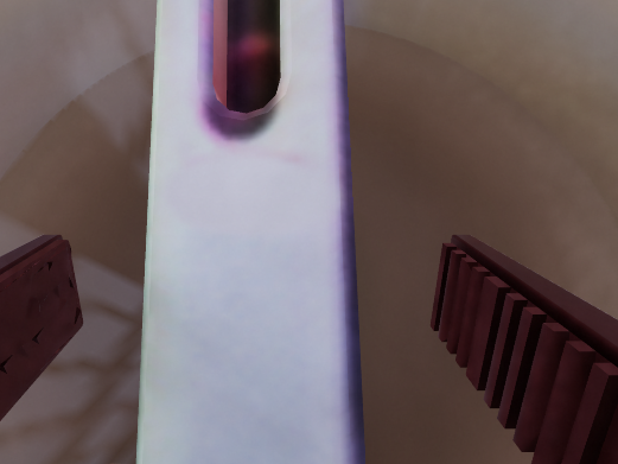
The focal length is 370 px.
So is pixel [253, 334] further from the camera than 0.062 meters, would you say? Reply YES or NO.

YES

Measure the straight-line distance from pixel [253, 334] to pixel [260, 215].

0.026 meters

What depth does the camera see pixel [164, 243] at?

0.083 meters

How far into the scene is pixel [293, 413], counting from the camera?

0.077 meters

Pick the nearer of pixel [574, 424] and pixel [197, 296].

pixel [574, 424]

What depth does the camera see pixel [314, 166] at?

0.083 meters

Can you estimate how far pixel [574, 424] is from pixel [293, 413]?

0.048 meters

